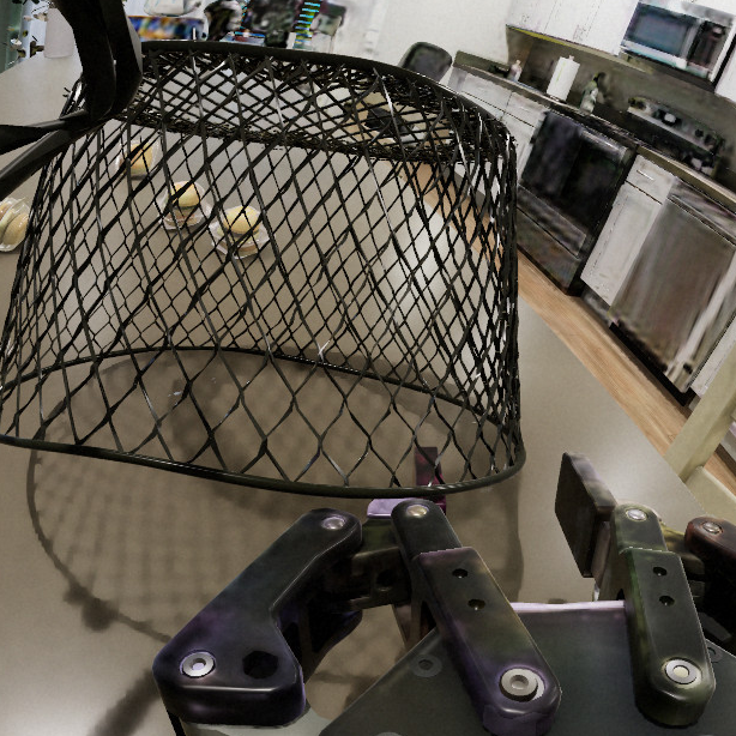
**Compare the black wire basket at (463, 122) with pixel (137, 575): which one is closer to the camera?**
the black wire basket at (463, 122)

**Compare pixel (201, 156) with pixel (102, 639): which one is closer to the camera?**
pixel (102, 639)

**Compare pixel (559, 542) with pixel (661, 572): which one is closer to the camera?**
pixel (661, 572)

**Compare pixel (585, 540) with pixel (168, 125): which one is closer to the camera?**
pixel (585, 540)

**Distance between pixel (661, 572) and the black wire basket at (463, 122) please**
about 122 mm

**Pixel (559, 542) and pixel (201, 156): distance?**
about 514 mm

